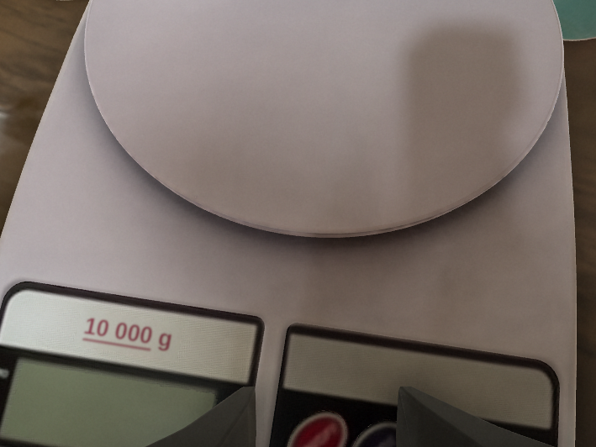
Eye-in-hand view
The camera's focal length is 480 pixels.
The camera's distance to the surface at 241,167 comes out to 124 millimeters.
Of the two, the surface at 165,397 and the surface at 50,52, the farther is the surface at 50,52.
The depth at the surface at 37,428 is 119 millimeters.
The surface at 49,206 lies at roughly 132 millimeters from the camera.
The camera sees the surface at 423,131 at a depth of 129 millimeters.
Looking through the camera, the surface at 380,186 is about 123 millimeters away.
distance from the surface at 380,186 to the surface at 423,131 is roughly 21 millimeters
